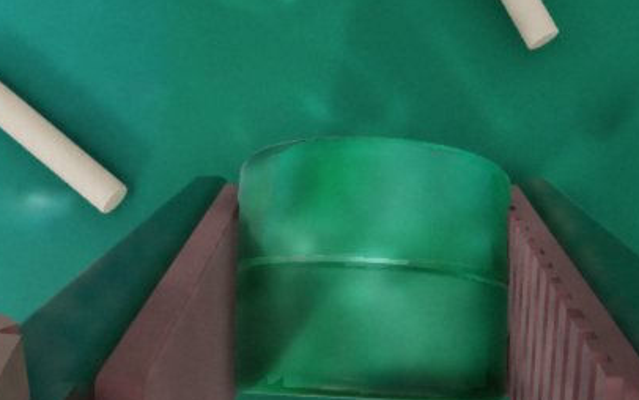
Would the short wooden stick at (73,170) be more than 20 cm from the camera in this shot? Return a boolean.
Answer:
false
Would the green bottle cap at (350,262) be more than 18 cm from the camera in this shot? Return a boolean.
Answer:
false
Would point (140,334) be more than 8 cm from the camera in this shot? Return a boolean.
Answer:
false
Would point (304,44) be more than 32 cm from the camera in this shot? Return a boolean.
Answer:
false
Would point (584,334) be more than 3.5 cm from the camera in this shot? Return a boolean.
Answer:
true
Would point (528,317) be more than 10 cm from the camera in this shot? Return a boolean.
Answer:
false
